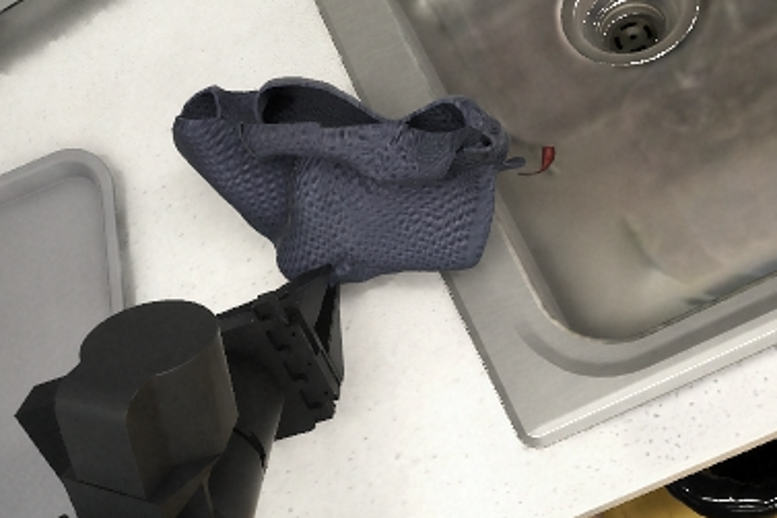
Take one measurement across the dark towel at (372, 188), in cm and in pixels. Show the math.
True span ~ 19.6 cm
Edge pixels: (193, 168), (494, 203)
Span in pixels = sqrt((494 - 193)**2 + (203 - 168)**2) = 303 px
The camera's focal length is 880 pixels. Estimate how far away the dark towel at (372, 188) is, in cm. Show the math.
Distance = focal length * true span / span in pixels = 880 * 19.6 / 303 = 56.9 cm
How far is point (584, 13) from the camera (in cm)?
79.1
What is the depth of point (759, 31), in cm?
69.5
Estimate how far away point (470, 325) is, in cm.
57.0
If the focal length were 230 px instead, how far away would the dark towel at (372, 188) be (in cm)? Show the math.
Distance = focal length * true span / span in pixels = 230 * 19.6 / 303 = 14.9 cm
